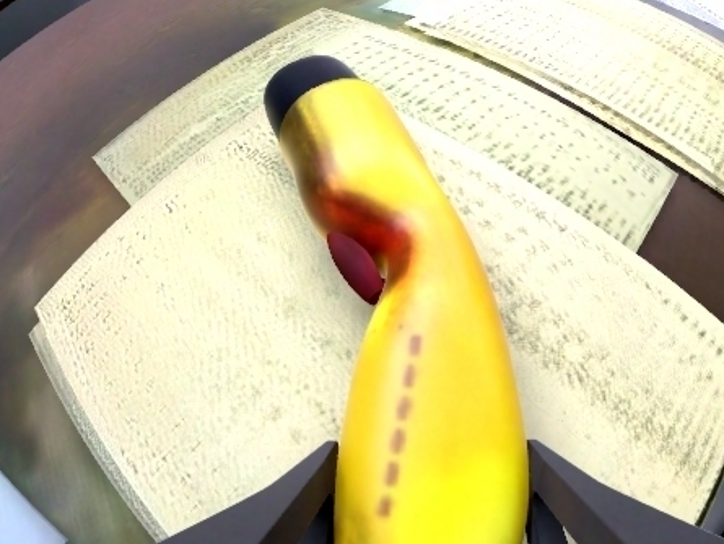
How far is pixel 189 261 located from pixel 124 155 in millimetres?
107

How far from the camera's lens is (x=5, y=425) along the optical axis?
148mm

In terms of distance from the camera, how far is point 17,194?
0.763 ft

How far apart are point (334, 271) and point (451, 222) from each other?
5.4cm

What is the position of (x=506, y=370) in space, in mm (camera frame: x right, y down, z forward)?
(36, 24, 101)

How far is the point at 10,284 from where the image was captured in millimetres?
191

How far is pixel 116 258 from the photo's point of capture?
0.592 feet

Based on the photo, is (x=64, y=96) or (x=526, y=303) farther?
(x=64, y=96)

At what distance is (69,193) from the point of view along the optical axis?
220 mm

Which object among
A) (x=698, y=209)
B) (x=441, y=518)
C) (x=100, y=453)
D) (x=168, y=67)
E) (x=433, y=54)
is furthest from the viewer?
(x=168, y=67)

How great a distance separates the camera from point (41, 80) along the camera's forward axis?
329 millimetres

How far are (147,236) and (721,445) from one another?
255 mm

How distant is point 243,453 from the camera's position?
0.130 m

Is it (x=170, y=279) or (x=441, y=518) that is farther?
(x=170, y=279)

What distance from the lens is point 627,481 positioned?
0.110 meters

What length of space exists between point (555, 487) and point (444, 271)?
6.0 centimetres

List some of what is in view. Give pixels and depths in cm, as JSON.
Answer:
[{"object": "cream form sheet", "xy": [433, 77], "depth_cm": 22.7}]

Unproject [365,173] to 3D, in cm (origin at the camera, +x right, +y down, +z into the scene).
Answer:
(0.1, -3.0, 13.0)
